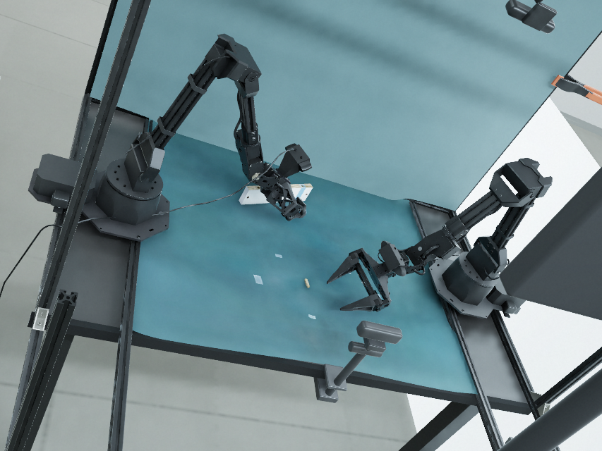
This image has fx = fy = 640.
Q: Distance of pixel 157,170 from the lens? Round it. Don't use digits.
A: four feet
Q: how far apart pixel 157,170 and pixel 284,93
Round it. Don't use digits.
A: two feet
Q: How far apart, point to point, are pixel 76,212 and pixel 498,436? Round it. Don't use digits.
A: three feet
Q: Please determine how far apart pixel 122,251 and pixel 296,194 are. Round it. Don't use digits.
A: two feet
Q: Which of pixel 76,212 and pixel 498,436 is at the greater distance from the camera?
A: pixel 498,436
